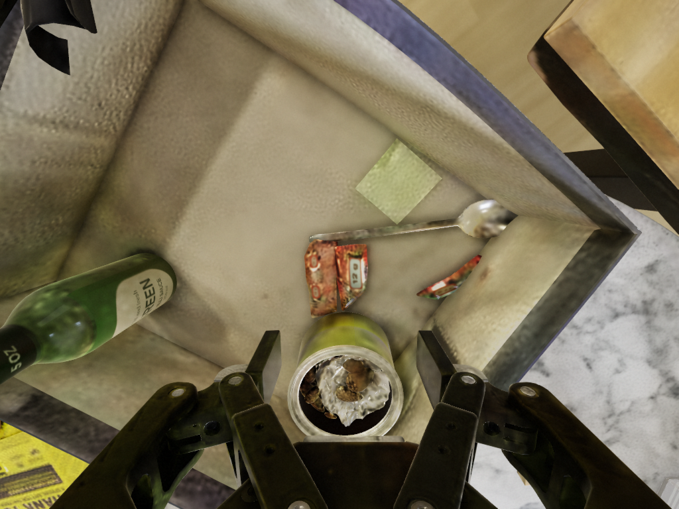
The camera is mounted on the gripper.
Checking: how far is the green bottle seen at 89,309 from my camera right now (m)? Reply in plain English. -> The range from the camera to the green bottle seen at 89,309 is 0.182 m.
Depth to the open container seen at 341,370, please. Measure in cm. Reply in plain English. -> The depth of the open container seen at 341,370 is 25.6 cm.
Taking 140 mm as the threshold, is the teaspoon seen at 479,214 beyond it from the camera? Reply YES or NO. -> YES
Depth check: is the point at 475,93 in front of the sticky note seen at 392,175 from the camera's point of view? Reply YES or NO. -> YES
